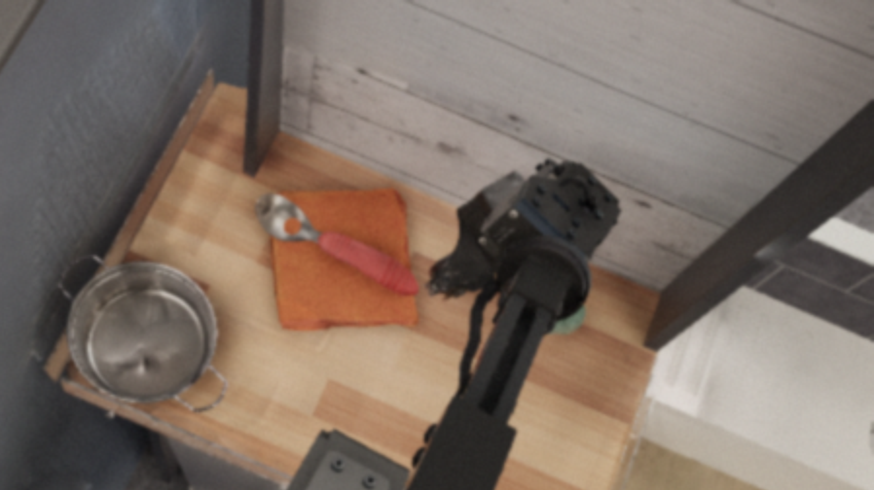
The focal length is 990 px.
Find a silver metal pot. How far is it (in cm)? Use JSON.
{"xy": [135, 310], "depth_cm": 72.0}
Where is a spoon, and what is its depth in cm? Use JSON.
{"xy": [382, 265], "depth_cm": 73.0}
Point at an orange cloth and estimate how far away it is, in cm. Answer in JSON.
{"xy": [304, 296], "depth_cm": 72.9}
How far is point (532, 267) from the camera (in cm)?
45.9
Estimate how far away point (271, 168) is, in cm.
76.6
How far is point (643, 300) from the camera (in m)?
0.770
